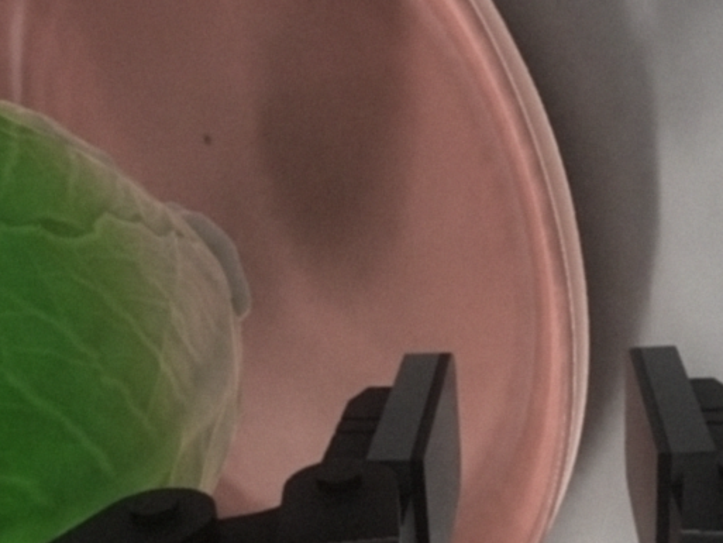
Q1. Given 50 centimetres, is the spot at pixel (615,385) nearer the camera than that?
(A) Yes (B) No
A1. (A) Yes

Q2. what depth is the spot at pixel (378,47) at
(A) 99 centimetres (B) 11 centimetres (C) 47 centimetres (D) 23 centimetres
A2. (D) 23 centimetres

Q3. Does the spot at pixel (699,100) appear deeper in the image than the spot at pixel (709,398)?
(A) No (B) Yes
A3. (B) Yes

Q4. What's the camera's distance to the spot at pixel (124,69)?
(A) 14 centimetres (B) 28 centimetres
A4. (B) 28 centimetres

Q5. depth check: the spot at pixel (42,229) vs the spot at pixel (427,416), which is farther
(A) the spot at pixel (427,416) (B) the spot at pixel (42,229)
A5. (B) the spot at pixel (42,229)

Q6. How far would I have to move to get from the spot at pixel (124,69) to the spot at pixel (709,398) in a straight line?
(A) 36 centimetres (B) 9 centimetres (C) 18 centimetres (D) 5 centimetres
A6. (C) 18 centimetres

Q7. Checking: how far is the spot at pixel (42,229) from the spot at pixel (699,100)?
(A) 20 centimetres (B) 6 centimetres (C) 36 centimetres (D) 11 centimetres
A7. (D) 11 centimetres

